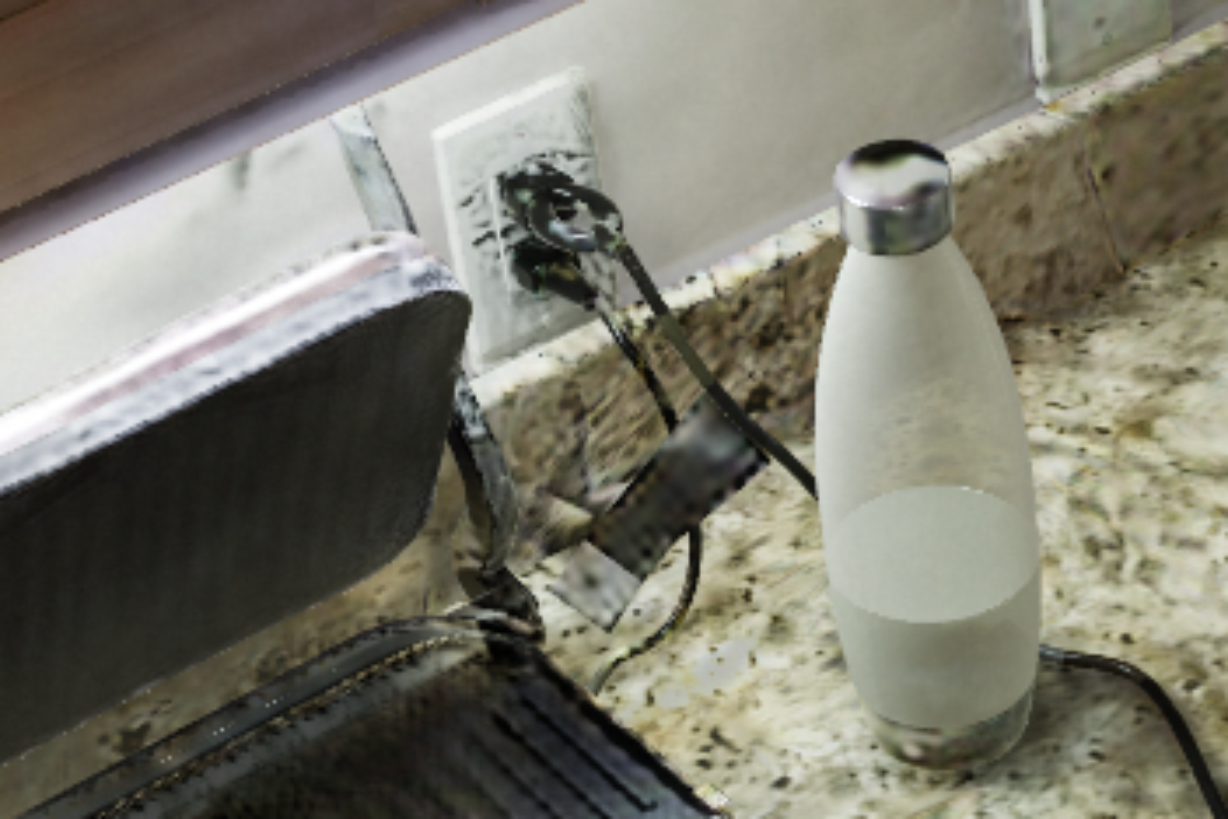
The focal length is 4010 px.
**Teleop here, how wide is the translucent bottle at (946, 386) so I can set the jaws? Round it.**
My estimate is 8 cm.

